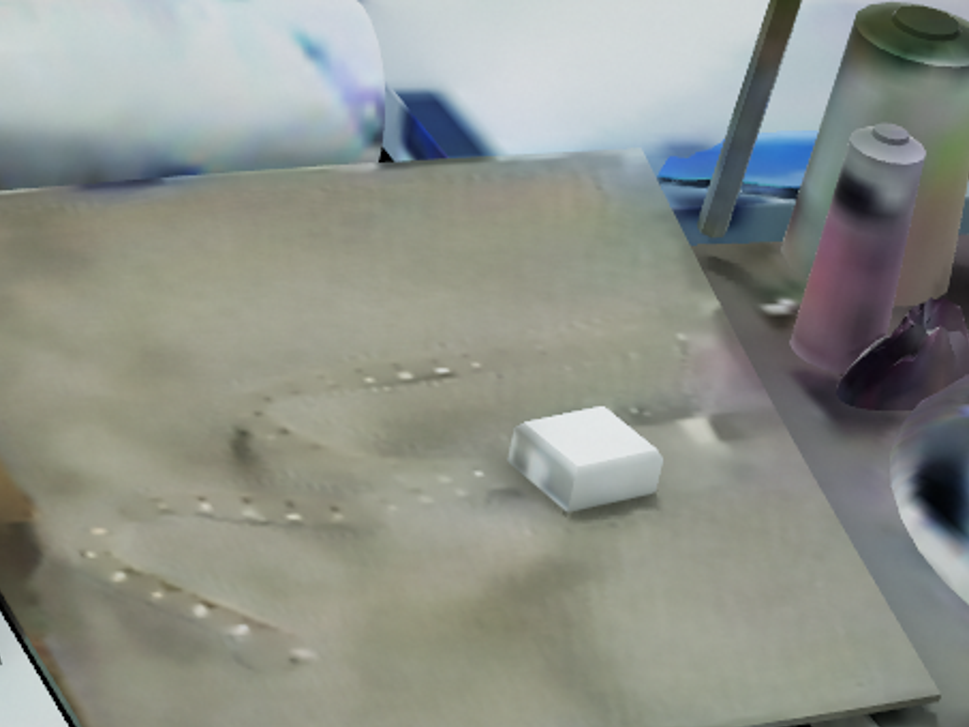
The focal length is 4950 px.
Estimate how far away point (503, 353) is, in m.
2.411
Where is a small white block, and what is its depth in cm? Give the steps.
Location: (578, 445)
Endpoints: (521, 472), (652, 445)
Size in pixels = √((652 − 521)² + (472 − 445)²) = 134 px
Real size ≈ 6.2 cm
Distance from the camera = focal length × real size ÷ size in pixels = 4950 × 6.2 ÷ 134 = 229.0 cm
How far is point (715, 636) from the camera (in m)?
2.230
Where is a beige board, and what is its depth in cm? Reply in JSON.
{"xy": [270, 349], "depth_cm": 237.0}
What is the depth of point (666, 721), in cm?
216.4
